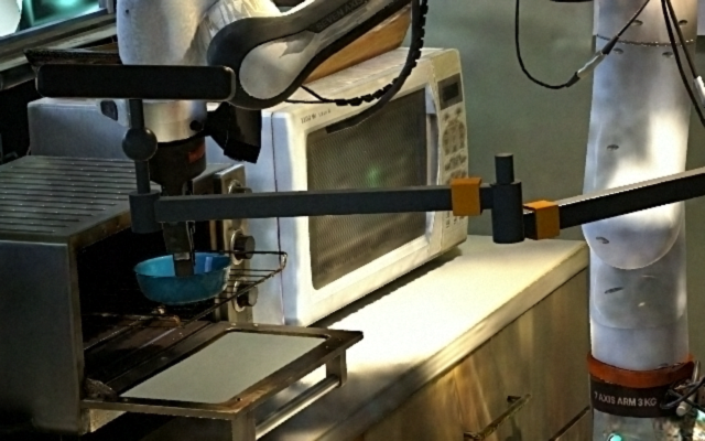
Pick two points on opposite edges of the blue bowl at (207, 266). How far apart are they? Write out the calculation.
True size ≈ 10.3 cm
Opposite edges: (138, 283), (228, 275)
Size in pixels = sqrt((228 - 138)^2 + (283 - 275)^2) = 90 px
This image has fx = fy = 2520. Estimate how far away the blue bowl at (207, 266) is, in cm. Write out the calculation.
Depth = focal length * true size / size in pixels = 2520 * 10.3 / 90 = 288.4 cm
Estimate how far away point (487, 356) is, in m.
3.371
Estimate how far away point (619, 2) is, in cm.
275.3
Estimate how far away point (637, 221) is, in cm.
272.1
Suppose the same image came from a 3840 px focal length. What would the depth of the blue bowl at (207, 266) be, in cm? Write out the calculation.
Depth = focal length * true size / size in pixels = 3840 * 10.3 / 90 = 439.5 cm
